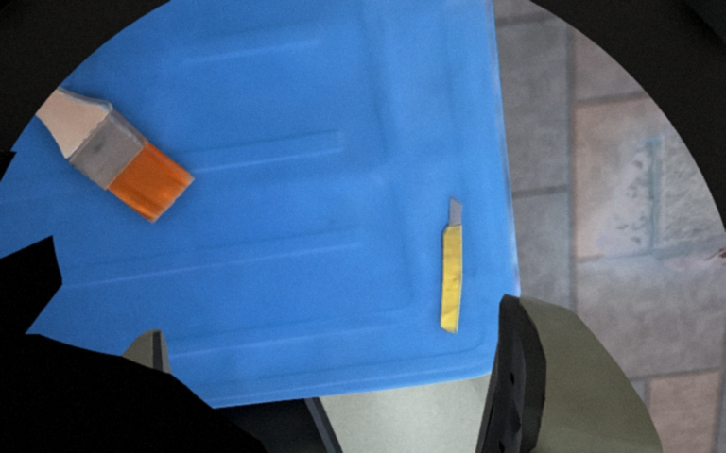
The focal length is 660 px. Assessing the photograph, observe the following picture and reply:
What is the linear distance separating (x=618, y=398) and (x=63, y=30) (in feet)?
0.298

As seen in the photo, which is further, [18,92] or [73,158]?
[73,158]

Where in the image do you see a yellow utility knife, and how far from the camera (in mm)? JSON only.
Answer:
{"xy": [454, 256], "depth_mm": 321}

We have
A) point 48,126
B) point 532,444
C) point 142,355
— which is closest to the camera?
point 532,444

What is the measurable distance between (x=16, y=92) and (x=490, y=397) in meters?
0.120

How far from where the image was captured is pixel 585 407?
0.296 feet

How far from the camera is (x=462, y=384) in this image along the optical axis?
0.586 m

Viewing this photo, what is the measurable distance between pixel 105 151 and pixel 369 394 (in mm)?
349

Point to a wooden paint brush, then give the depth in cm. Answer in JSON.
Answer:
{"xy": [122, 167], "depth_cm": 29.6}

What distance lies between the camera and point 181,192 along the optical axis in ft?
0.999

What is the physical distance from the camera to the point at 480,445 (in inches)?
5.24

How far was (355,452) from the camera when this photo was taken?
22.93 inches

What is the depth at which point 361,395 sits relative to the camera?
56.8cm

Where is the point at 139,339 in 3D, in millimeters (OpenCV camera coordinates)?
(-43, 22, 125)

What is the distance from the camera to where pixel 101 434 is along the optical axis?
17 mm

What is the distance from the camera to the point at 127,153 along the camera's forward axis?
29.3 cm

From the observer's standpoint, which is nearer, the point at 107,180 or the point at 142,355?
the point at 142,355

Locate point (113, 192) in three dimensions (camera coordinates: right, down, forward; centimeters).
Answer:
(-11.5, -1.6, 30.3)

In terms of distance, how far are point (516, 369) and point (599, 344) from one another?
1.3 cm
